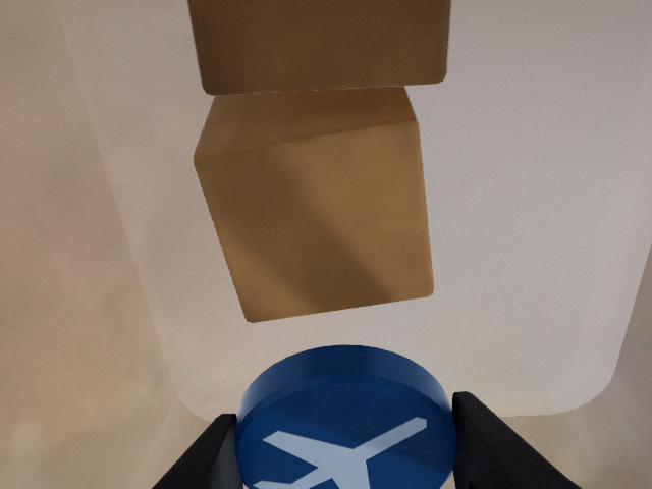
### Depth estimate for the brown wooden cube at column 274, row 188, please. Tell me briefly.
Approximately 0.081 meters.

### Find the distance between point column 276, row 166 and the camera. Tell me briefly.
0.080 meters or so.

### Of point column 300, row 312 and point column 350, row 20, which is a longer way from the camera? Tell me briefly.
That's point column 300, row 312.

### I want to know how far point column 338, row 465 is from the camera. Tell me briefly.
It's 0.107 meters away.

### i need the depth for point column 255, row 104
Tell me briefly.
It's about 0.090 meters away.

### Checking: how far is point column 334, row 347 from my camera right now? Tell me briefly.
Looks like 0.102 meters.

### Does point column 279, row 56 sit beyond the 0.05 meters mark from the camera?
yes

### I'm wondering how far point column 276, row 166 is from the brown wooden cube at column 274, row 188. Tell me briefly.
Roughly 0.003 meters in a straight line.

